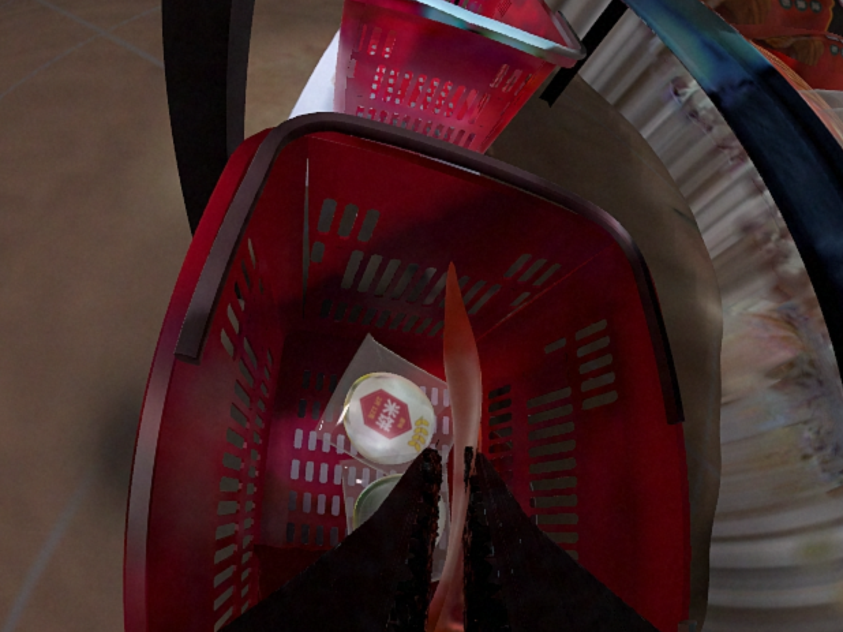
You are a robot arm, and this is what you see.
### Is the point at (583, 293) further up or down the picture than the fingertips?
In the picture, the point at (583, 293) appears further up.

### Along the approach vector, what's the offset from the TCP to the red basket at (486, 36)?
Estimated 26 cm.

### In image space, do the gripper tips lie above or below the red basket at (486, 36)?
The gripper tips appear below the red basket at (486, 36) in the image.

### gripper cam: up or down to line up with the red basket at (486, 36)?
Camera frame says up.

